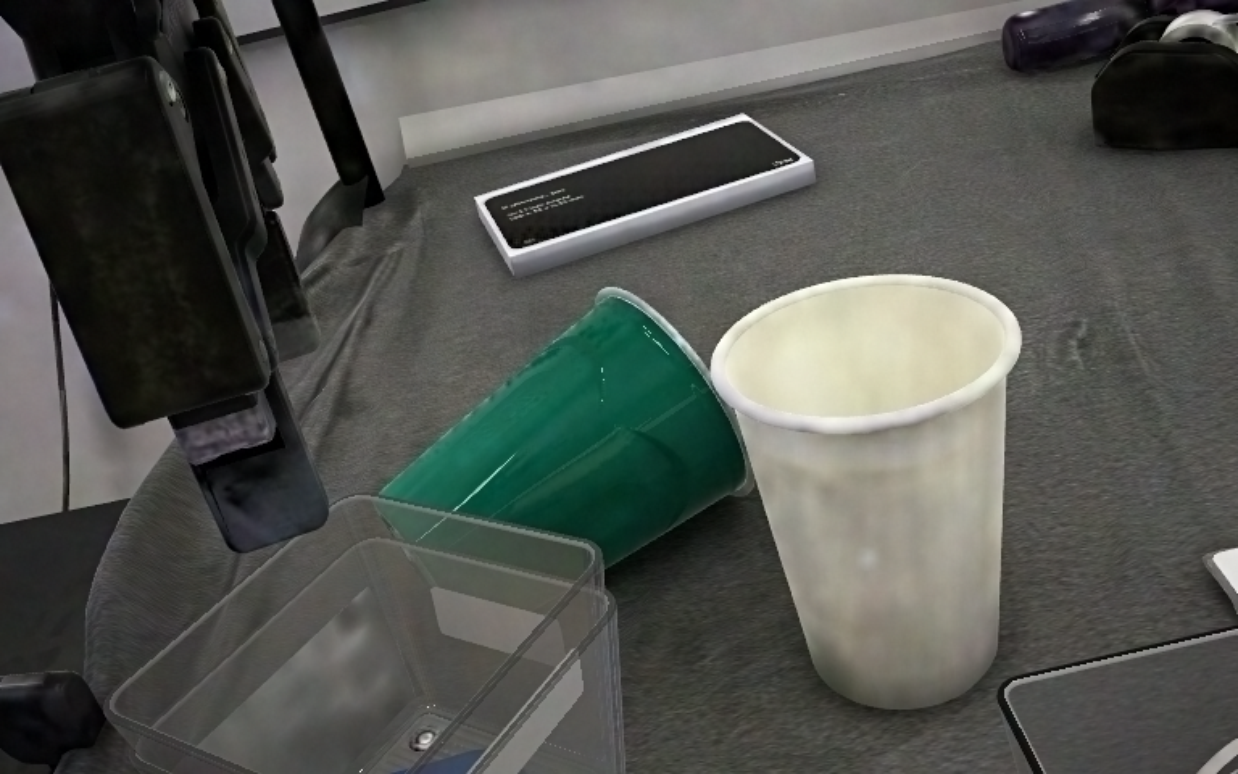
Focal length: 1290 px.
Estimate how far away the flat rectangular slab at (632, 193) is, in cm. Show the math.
Actual size ≈ 19.5 cm
Edges: (493, 238), (789, 144)
Size in pixels = √((789 − 493)² + (238 − 144)²) = 311 px
Depth = focal length × actual size ÷ size in pixels = 1290 × 19.5 ÷ 311 = 80.9 cm
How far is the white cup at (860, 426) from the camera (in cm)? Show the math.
Actual size ≈ 13.2 cm
Edges: (839, 693), (872, 275)
Size in pixels = √((872 − 839)² + (693 − 275)²) = 419 px
Depth = focal length × actual size ÷ size in pixels = 1290 × 13.2 ÷ 419 = 40.6 cm
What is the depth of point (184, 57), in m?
0.26
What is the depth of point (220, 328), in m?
0.22
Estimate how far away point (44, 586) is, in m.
0.58
